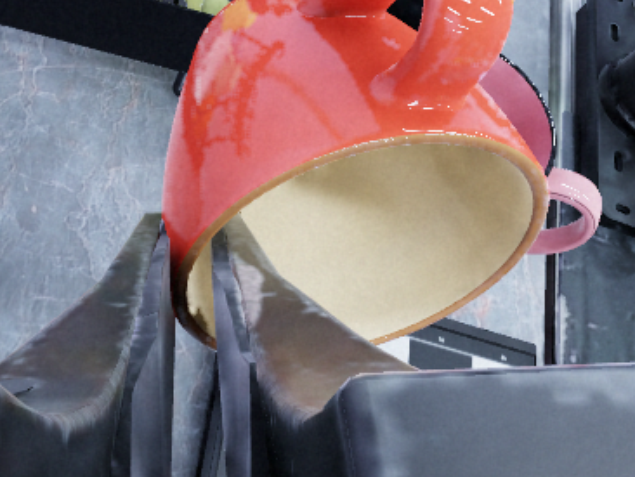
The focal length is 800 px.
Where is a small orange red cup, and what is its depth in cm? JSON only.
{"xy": [339, 188], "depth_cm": 17.4}
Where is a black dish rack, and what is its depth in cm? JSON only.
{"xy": [139, 28], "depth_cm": 41.0}
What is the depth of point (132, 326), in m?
0.093
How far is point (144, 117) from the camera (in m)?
0.453
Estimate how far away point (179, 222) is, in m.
0.126
